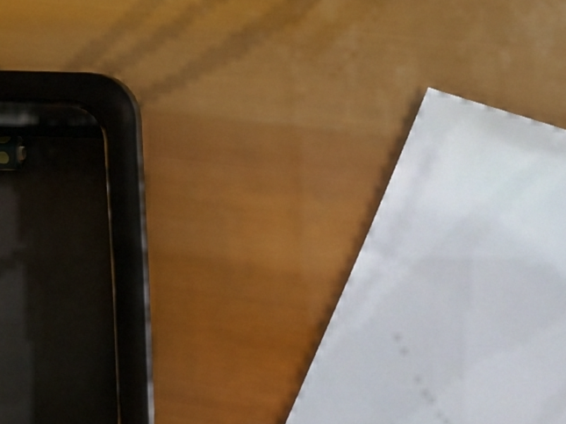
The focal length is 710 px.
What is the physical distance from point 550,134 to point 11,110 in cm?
14.4

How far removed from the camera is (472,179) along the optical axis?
20.9cm

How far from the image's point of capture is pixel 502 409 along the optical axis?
0.229m

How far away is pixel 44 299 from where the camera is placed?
216 mm

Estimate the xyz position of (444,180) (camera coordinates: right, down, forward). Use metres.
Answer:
(0.045, -0.009, 0.210)

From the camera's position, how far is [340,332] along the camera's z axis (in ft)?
0.738

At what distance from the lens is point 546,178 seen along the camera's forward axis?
209 millimetres

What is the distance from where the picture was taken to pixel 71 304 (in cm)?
21.6

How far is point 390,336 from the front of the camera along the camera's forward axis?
0.736ft

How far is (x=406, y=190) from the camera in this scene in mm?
211

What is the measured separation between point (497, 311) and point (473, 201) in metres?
0.035

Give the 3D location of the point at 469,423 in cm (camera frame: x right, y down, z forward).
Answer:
(5.7, 6.6, 23.1)

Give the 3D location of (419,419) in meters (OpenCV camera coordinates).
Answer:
(0.042, 0.065, 0.232)

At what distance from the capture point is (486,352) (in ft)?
0.735

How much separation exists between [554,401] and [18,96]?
0.178 meters
